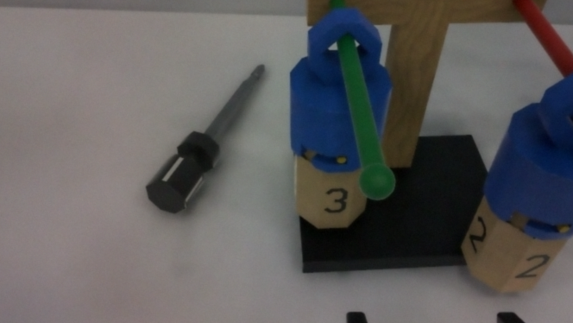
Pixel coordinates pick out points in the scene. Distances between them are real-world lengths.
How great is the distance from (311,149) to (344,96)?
0.107 ft

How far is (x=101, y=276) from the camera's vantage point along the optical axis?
289mm

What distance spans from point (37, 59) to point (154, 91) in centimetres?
11.8

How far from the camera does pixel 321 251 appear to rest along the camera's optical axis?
28.5 centimetres

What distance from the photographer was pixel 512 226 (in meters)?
0.227

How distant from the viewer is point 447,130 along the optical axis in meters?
0.371

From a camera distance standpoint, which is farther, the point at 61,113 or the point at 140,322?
the point at 61,113

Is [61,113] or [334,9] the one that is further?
[61,113]

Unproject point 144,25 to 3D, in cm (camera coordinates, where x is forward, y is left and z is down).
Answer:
(47.0, 13.5, -13.0)

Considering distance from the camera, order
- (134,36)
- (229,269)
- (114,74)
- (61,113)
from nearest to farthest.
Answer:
1. (229,269)
2. (61,113)
3. (114,74)
4. (134,36)

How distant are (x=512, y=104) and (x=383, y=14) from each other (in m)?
0.202

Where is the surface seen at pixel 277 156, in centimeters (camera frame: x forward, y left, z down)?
(35.3, 0.6, -0.3)

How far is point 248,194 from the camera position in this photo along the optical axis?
33.0 centimetres

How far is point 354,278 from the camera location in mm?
287

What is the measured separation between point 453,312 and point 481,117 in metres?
0.171

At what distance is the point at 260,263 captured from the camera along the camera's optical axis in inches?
11.58

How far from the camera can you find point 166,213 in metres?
0.320

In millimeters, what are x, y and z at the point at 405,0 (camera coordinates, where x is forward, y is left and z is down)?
(237, -58, -79)

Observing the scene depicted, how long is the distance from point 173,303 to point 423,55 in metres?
0.195

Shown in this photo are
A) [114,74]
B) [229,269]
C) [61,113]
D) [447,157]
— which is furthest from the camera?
[114,74]

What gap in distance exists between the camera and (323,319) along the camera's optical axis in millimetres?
270

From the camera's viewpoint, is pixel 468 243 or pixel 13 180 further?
pixel 13 180

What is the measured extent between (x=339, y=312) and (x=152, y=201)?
5.28 inches
